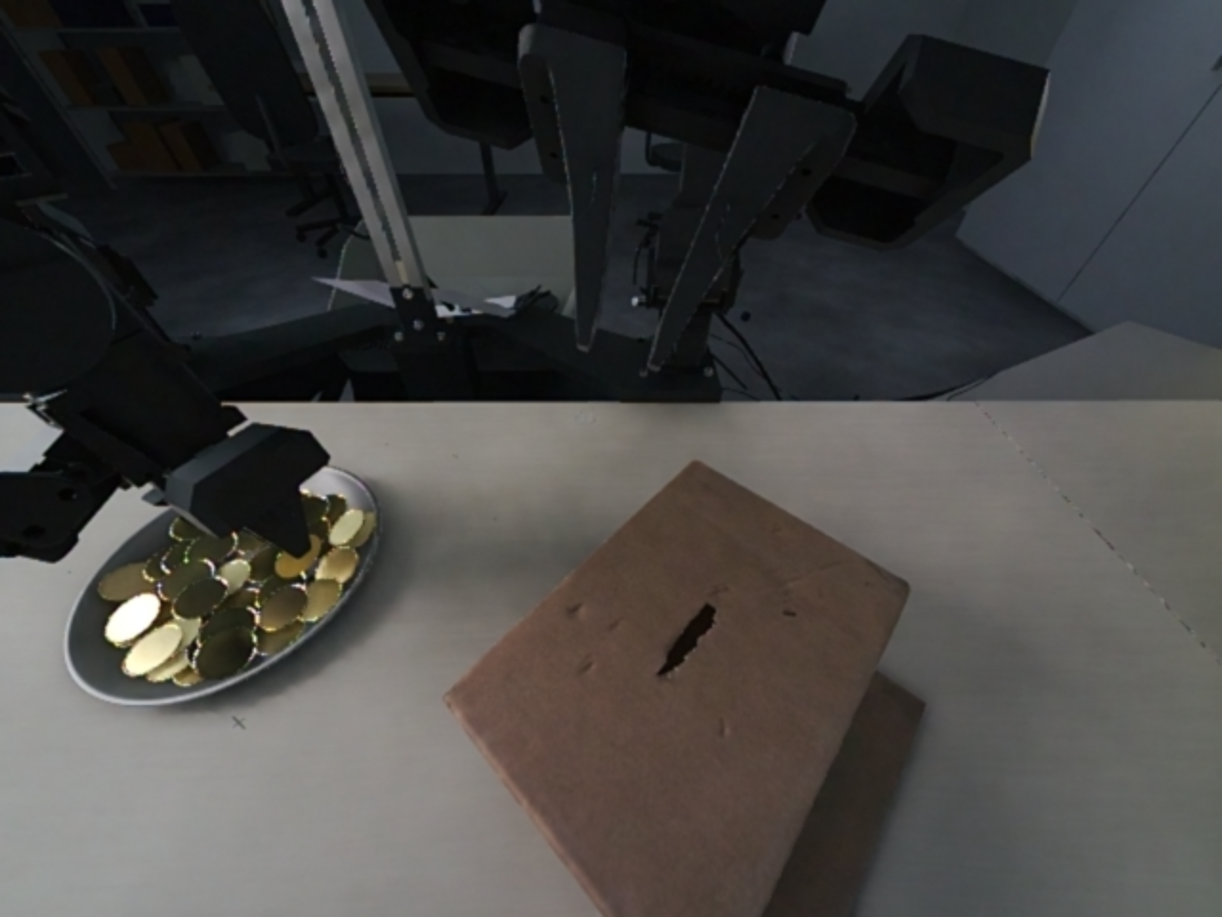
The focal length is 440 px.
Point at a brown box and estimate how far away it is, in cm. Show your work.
Pixel: (657, 684)
Edge pixels: (570, 872), (893, 573)
Apparent size = sqrt((893 - 570)^2 + (872 - 573)^2) = 440 px
Actual size: about 19.4 cm
Depth = focal length * actual size / apparent size = 440 * 19.4 / 440 = 19.4 cm
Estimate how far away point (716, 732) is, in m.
0.18
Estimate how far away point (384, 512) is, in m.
0.39
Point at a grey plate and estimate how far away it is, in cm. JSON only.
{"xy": [90, 642], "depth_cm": 29.7}
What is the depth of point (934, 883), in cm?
22.4
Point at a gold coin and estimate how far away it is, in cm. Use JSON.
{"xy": [115, 629], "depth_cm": 30.7}
